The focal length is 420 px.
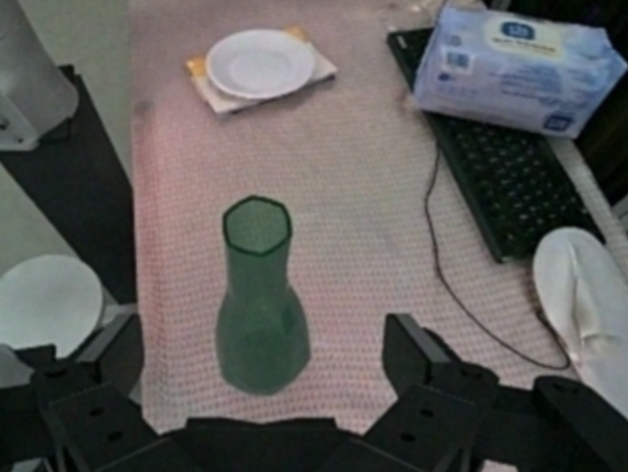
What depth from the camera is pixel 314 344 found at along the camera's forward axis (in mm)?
476

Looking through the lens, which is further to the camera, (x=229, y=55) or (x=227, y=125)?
(x=229, y=55)

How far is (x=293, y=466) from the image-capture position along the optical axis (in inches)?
2.71

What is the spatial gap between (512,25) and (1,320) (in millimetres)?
902

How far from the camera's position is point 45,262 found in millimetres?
714

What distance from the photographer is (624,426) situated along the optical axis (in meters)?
0.087

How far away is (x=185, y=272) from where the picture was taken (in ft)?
1.664

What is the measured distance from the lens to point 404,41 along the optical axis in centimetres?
76.1

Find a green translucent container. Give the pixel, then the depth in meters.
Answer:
(251, 302), 0.274 meters

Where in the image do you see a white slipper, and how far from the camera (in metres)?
(602, 302), 0.531 metres

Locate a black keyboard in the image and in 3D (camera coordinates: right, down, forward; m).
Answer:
[542,195], at (0.288, -0.046, 0.607)

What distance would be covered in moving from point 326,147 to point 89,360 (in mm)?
568

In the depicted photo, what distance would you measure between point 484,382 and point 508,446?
1.6 centimetres

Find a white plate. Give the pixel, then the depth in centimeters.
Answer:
(289, 61), 71.7 centimeters

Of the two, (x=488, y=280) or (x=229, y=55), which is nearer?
(x=488, y=280)

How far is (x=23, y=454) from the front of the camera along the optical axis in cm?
8.5

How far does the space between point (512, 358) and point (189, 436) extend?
494 millimetres

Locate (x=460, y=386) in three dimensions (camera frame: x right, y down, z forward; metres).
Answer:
(0.032, 0.035, 0.097)

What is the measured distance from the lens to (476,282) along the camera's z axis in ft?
1.779

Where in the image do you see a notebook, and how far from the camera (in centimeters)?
(223,103), 65.2 centimeters

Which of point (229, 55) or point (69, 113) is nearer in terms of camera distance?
point (69, 113)

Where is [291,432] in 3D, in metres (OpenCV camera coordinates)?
(-0.005, 0.039, 0.078)
